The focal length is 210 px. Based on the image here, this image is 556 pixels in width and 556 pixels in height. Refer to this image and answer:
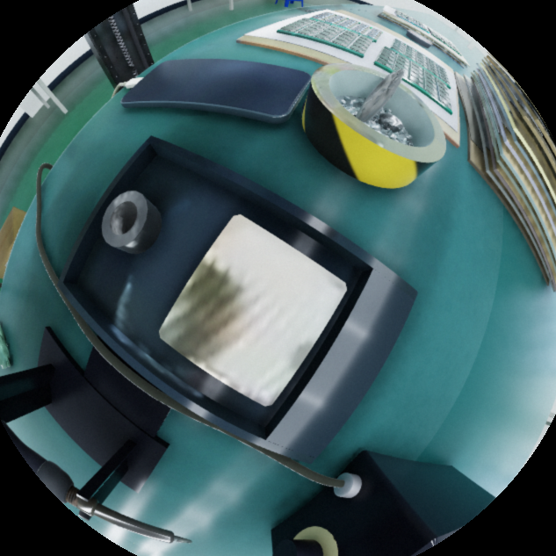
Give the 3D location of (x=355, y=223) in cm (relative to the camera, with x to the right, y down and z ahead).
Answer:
(4.4, -3.1, 11.3)

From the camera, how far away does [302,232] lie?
10.5 cm

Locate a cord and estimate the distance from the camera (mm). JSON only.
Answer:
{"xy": [157, 393], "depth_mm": 85}

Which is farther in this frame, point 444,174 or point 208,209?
point 444,174

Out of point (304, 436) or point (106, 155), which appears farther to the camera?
point (106, 155)

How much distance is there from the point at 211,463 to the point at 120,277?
4.80 inches

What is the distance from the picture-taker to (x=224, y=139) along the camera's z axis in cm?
11.2

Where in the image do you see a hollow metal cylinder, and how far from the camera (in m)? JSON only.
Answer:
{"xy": [119, 229], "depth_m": 0.090}

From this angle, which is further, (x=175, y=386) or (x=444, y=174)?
(x=444, y=174)

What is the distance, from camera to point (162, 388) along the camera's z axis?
80 mm

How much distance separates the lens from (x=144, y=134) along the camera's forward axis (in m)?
0.109

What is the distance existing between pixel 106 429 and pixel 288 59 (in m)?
0.336

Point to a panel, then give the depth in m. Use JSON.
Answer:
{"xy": [361, 51], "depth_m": 0.128}

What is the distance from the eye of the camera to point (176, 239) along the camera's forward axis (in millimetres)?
99

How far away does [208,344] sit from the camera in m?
0.075

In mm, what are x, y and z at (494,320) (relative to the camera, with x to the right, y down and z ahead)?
(194, 37, 118)

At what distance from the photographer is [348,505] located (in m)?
0.065

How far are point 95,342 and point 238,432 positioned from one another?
91 millimetres

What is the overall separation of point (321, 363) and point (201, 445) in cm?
8.8

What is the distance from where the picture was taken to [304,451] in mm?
81
